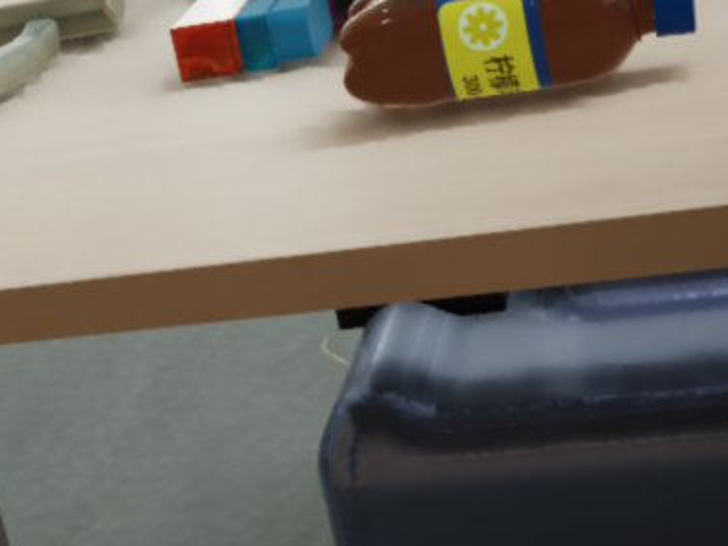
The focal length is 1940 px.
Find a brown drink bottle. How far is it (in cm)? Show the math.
Position in the image: (577, 14)
Opposite edges: (344, 53), (654, 8)
Size in the image = √((654 − 344)² + (53 − 8)²) = 313 px
True size ≈ 14.2 cm
Depth = focal length × true size ÷ size in the image = 1940 × 14.2 ÷ 313 = 88.0 cm
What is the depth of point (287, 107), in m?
0.984
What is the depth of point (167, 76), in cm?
110.7
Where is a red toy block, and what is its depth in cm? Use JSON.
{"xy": [202, 45], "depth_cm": 106.7}
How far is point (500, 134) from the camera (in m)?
0.860
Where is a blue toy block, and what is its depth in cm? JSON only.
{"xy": [291, 35], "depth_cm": 105.2}
